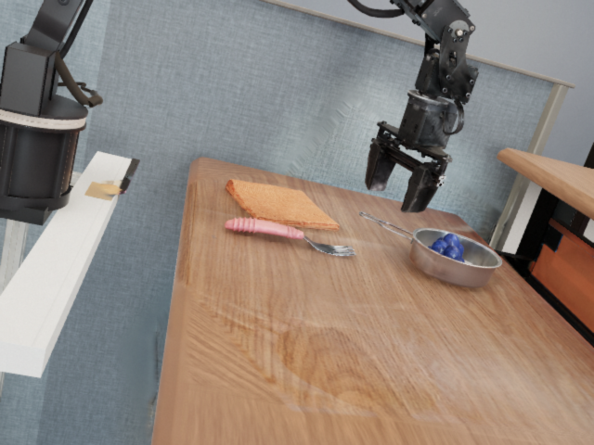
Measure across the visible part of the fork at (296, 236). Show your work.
Real span ≈ 13.5 cm
Edges: (227, 220), (353, 250)
Span in pixels = √((353 - 227)² + (250 - 220)²) = 130 px
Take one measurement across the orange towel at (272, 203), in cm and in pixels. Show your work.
Real span ≈ 11.7 cm
Edges: (229, 195), (327, 215)
Span in pixels = √((327 - 229)² + (215 - 195)²) = 100 px
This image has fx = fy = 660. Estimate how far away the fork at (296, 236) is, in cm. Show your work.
Distance from the camera = focal length × real span / span in pixels = 660 × 13.5 / 130 = 68.5 cm
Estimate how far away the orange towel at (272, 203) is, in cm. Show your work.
Distance from the camera = focal length × real span / span in pixels = 660 × 11.7 / 100 = 77.2 cm
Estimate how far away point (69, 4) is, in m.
0.527
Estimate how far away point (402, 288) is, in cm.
64.1
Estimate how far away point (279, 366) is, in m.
0.449
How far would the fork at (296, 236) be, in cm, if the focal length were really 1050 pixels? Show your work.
Distance from the camera = focal length × real span / span in pixels = 1050 × 13.5 / 130 = 109.0 cm
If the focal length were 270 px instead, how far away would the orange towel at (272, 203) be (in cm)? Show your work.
Distance from the camera = focal length × real span / span in pixels = 270 × 11.7 / 100 = 31.6 cm
